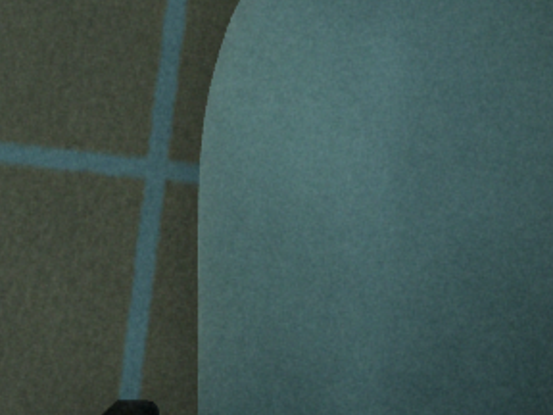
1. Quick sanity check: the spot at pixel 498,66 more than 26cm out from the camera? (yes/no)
no
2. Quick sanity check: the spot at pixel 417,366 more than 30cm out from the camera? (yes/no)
no
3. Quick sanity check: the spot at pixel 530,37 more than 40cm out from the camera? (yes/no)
no
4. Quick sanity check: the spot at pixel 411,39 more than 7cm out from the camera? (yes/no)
yes
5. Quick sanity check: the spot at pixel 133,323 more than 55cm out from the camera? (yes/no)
no
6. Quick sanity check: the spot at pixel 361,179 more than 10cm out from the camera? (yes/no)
yes
